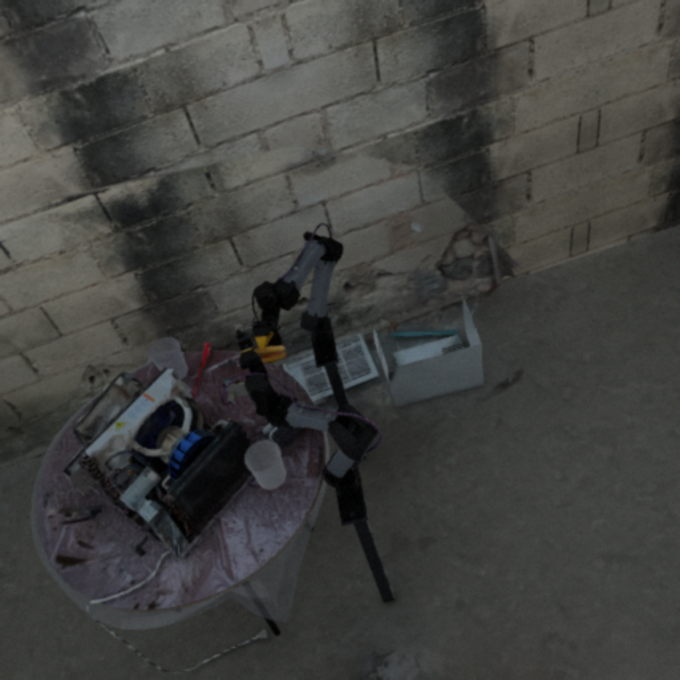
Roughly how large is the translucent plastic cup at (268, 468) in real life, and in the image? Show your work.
Actual span ≈ 15.7 cm
Endpoints: (255, 442), (278, 487)
Span in the image = √((278 - 255)² + (487 - 442)²) = 51 px
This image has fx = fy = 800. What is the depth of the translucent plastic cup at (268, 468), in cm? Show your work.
Depth = focal length · actual span / span in the image = 800 · 15.7 / 51 = 246.3 cm
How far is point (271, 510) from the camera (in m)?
2.439
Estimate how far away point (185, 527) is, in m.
2.452
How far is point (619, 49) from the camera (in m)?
3.078
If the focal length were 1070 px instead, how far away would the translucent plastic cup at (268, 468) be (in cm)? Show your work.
Depth = focal length · actual span / span in the image = 1070 · 15.7 / 51 = 329.4 cm
